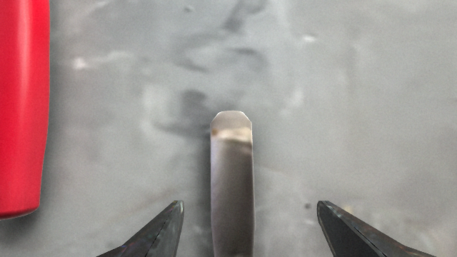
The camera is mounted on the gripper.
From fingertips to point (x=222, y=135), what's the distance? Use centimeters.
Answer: 2.6 cm.
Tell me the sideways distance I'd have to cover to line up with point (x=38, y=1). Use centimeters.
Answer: Left: 8.4 cm.
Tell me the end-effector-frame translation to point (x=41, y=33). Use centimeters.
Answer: Left: 8.2 cm; up: 5.9 cm; forward: 3.0 cm.
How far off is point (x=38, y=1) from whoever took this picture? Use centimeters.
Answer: 9.6 cm.
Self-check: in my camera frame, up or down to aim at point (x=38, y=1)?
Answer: Up.
